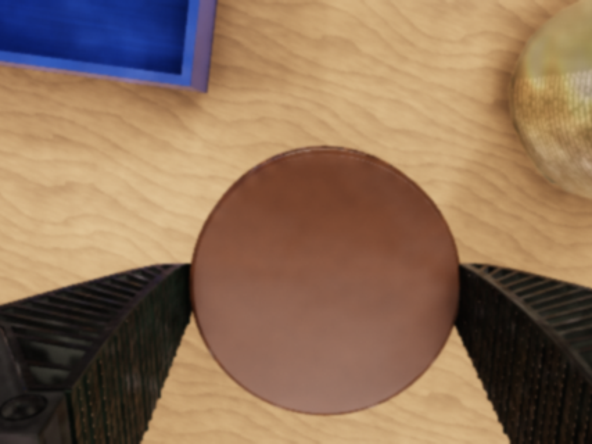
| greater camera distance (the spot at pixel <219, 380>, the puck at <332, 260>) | The spot at pixel <219, 380> |
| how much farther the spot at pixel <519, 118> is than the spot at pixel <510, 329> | 9cm |
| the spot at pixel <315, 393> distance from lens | 15cm |
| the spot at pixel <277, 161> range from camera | 14cm |
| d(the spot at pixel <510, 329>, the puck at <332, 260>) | 4cm |
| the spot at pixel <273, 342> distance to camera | 14cm |
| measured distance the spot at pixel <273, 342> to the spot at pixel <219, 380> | 10cm |
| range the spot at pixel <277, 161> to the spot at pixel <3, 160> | 13cm |
